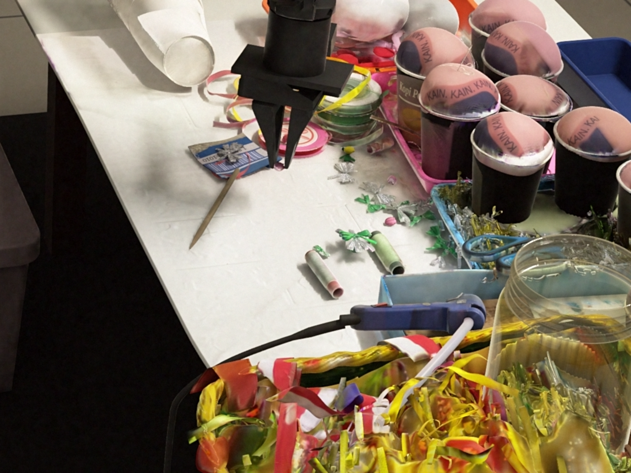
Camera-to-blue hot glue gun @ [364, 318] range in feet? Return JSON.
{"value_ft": 5.7}
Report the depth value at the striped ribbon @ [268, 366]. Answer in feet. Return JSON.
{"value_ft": 5.5}
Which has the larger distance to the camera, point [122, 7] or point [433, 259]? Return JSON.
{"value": "point [122, 7]"}
